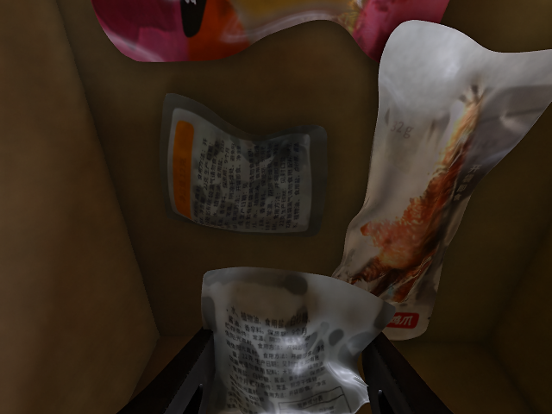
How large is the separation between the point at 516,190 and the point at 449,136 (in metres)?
0.065

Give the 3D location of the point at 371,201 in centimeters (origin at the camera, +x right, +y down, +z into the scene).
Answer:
(4.6, -0.3, 11.5)

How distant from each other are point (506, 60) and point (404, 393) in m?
0.107

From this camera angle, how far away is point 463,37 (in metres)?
0.072

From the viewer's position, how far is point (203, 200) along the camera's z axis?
0.387ft

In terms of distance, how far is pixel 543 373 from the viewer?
0.424ft

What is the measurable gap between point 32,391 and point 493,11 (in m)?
0.223

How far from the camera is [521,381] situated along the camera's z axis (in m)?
0.141

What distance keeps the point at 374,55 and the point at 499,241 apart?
12.3 centimetres

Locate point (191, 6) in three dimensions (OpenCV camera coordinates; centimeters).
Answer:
(-3.1, -7.3, 8.8)

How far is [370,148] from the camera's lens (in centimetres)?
11.5

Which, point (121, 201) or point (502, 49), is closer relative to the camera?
point (502, 49)

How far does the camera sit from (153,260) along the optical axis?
5.78 inches

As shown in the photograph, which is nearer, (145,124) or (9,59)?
(9,59)

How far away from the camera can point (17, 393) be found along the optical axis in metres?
0.083

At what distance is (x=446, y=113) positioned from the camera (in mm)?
91

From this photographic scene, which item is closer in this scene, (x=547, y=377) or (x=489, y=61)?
(x=489, y=61)

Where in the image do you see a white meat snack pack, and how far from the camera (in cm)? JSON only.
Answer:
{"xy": [496, 98], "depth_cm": 8.6}
